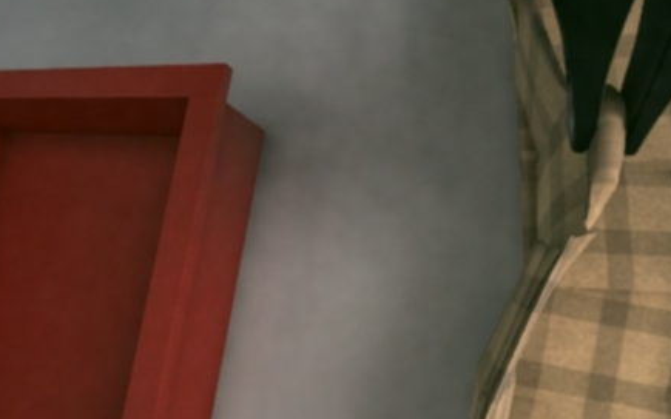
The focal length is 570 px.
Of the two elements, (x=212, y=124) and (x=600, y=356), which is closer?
(x=600, y=356)

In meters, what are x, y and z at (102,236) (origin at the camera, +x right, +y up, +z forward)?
(-0.182, -0.022, 0.465)

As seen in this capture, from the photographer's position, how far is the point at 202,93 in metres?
0.364

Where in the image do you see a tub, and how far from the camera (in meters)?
(116, 205), 0.467 meters

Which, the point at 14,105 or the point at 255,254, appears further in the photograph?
the point at 14,105

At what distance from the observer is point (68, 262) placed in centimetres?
47.2

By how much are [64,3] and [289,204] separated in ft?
1.049

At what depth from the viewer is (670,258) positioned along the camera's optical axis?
0.951 feet

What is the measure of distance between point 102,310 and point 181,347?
120 millimetres

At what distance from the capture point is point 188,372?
366 millimetres

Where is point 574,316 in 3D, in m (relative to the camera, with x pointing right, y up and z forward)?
(0.127, -0.057, 0.293)

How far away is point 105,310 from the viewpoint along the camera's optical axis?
44.5 cm

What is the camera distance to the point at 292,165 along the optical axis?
415 mm

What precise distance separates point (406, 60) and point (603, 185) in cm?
21.2

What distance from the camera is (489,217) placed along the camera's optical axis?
1.140 ft

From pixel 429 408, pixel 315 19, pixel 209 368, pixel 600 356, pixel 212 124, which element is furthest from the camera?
pixel 315 19

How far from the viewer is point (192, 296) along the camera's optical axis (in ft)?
1.199

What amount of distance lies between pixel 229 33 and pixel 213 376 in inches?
10.43
